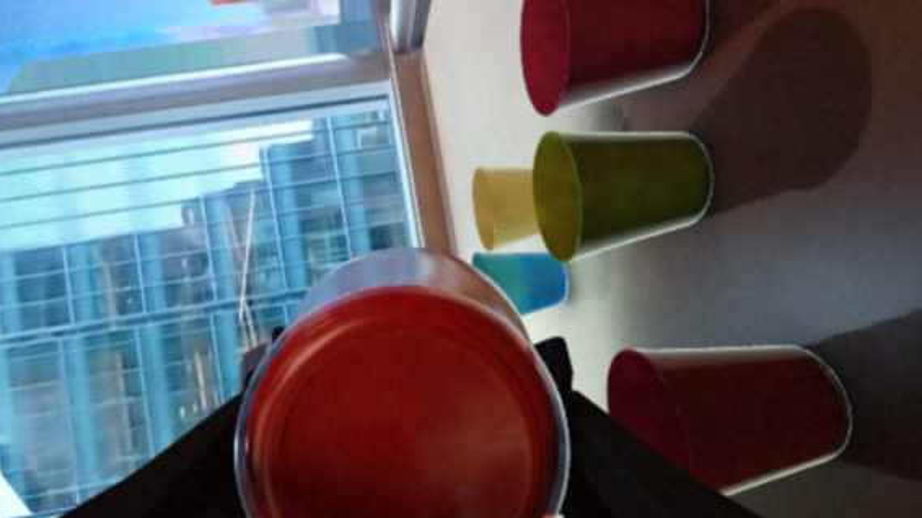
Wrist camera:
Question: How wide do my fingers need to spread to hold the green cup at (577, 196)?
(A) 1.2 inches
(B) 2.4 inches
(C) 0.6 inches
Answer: B

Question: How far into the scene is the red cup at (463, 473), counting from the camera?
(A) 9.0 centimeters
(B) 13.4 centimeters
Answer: A

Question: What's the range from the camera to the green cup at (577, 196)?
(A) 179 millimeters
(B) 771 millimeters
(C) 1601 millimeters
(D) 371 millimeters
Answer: D

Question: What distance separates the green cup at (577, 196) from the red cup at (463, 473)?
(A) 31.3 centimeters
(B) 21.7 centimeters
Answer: A

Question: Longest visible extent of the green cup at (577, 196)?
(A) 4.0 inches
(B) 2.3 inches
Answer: A

